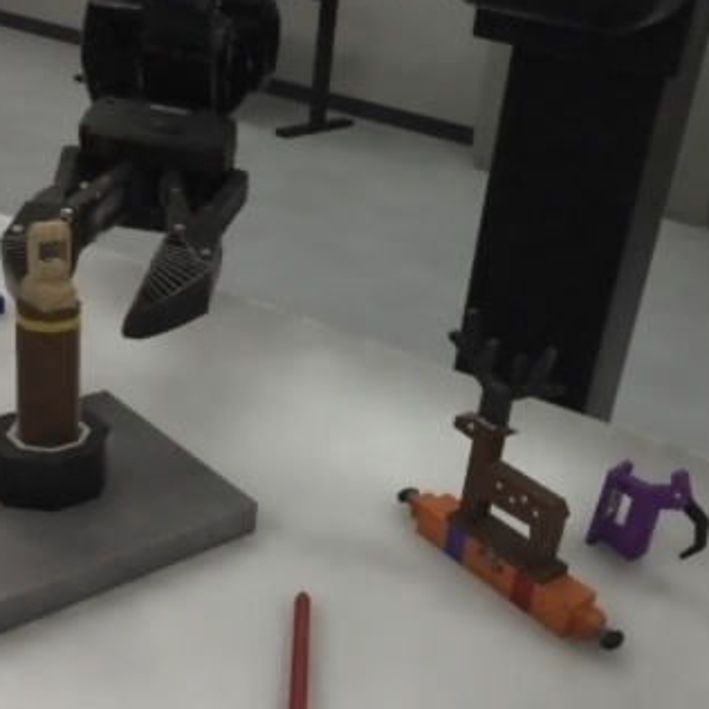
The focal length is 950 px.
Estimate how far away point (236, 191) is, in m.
0.513
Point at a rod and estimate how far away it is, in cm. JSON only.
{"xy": [299, 660], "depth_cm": 34.0}
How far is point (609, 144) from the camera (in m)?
0.875
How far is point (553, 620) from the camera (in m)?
0.387
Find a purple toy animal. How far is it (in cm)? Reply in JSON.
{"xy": [631, 535], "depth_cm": 44.2}
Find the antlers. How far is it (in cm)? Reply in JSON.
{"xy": [501, 407], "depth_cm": 39.5}
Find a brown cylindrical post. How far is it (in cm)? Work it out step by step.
Pixel: (54, 308)
Edges: (48, 222), (48, 448)
Span in pixels = 448 - 222 = 226 px
Real span ≈ 9.1 cm
Depth = focal length * real span / span in pixels = 950 * 9.1 / 226 = 38.3 cm
